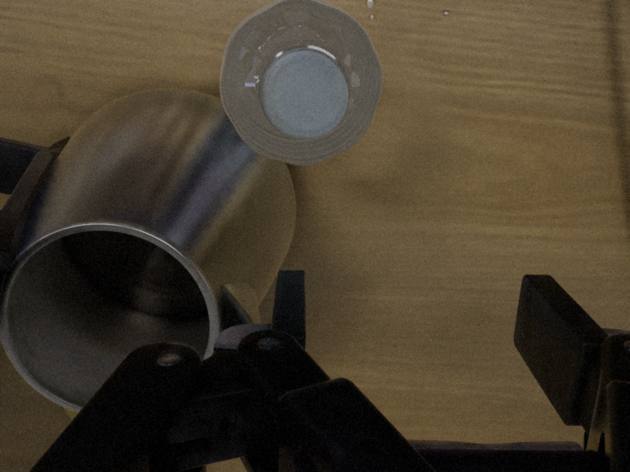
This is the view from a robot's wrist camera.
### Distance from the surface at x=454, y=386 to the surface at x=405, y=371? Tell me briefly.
Roughly 0.039m in a straight line.

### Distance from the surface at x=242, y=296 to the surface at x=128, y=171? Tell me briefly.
Roughly 0.067m in a straight line.

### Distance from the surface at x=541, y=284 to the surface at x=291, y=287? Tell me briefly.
Roughly 0.063m in a straight line.

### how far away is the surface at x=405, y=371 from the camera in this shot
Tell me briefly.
0.448m from the camera.

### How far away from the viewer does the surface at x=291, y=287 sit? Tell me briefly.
About 0.151m.

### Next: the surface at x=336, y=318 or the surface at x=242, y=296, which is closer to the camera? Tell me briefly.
That's the surface at x=242, y=296.

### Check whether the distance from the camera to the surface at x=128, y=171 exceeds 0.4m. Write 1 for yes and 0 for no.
0

